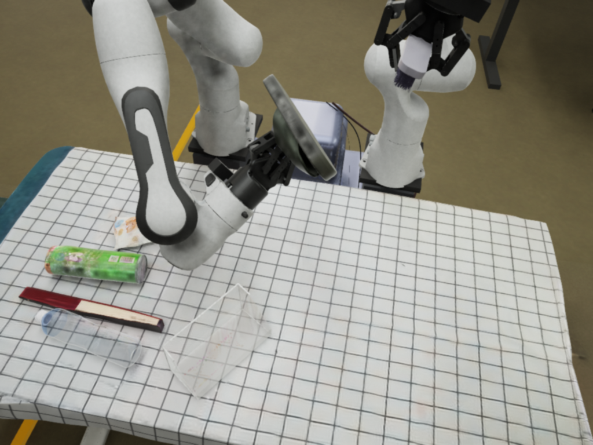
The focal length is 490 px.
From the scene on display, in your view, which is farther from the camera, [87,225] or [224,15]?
[87,225]

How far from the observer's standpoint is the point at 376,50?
1112 mm

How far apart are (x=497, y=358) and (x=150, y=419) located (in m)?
0.719

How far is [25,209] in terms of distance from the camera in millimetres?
1254

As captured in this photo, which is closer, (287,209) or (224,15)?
(224,15)

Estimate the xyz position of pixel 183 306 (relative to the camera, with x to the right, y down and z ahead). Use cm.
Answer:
(-25.0, 18.7, 109.3)

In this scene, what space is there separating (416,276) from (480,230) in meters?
0.246

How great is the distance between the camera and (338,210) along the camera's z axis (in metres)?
1.307

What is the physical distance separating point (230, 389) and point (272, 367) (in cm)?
9.5

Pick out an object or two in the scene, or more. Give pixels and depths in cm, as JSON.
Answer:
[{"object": "slipper", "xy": [289, 138], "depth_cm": 82.5}, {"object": "clear plastic holder", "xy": [200, 363], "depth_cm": 93.4}, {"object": "grey brush", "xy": [411, 58], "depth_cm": 64.3}, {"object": "green snack can", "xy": [89, 262], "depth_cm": 108.0}, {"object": "clear plastic bottle", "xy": [116, 350], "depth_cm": 95.8}, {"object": "folding fan", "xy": [130, 320], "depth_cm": 103.6}]

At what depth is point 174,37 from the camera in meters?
1.212

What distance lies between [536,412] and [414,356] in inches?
9.99

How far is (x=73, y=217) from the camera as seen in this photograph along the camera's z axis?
4.079 feet

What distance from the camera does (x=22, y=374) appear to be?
0.974 m

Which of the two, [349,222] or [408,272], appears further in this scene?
[349,222]

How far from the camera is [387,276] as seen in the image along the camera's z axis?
1177 millimetres

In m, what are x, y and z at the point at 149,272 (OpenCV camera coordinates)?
(-0.344, 0.116, 1.148)

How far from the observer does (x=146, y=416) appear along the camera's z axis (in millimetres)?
935
